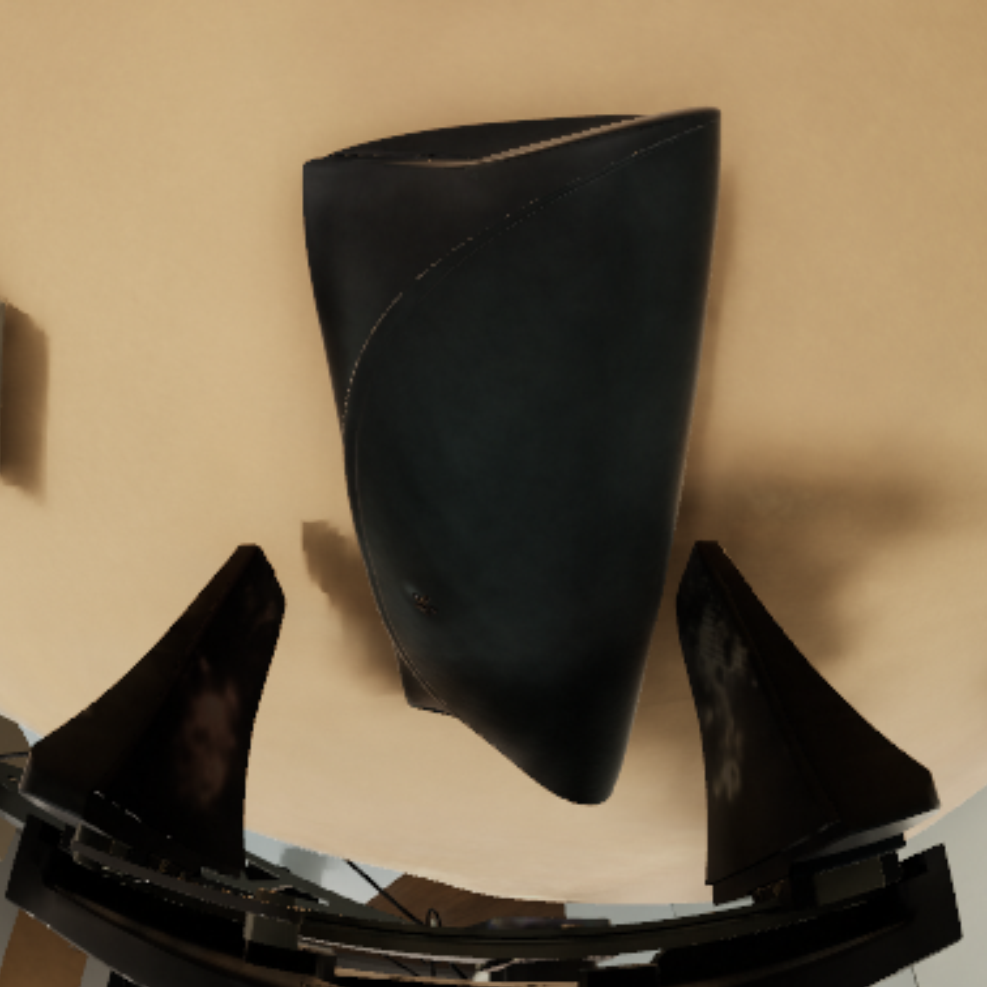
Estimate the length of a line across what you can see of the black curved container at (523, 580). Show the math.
Physical span ≈ 5.9 cm
Opposite edges: (344, 456), (686, 456)
Apparent span = 686 − 344 = 342 px
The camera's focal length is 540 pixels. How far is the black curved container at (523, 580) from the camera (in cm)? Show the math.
Depth = focal length × physical span ÷ apparent span = 540 × 5.9 ÷ 342 = 9.3 cm
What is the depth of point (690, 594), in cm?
11.1
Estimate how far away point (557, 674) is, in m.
0.107
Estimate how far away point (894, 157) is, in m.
0.081
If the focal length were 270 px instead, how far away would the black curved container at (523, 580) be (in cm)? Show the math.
Depth = focal length × physical span ÷ apparent span = 270 × 5.9 ÷ 342 = 4.7 cm
